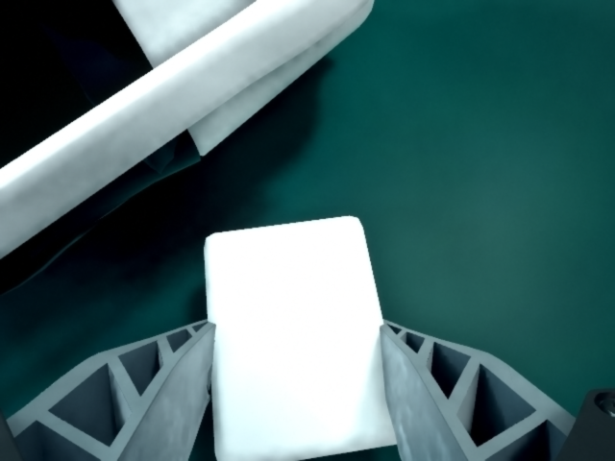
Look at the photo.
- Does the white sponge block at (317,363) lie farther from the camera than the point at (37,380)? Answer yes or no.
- No
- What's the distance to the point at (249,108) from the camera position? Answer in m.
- That's 0.116 metres.
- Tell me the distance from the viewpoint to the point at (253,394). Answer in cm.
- Close to 10.0 centimetres.
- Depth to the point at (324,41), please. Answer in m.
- Close to 0.118 metres.
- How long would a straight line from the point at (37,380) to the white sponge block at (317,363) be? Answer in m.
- Approximately 0.083 metres.
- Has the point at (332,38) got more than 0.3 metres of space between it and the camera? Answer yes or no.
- No
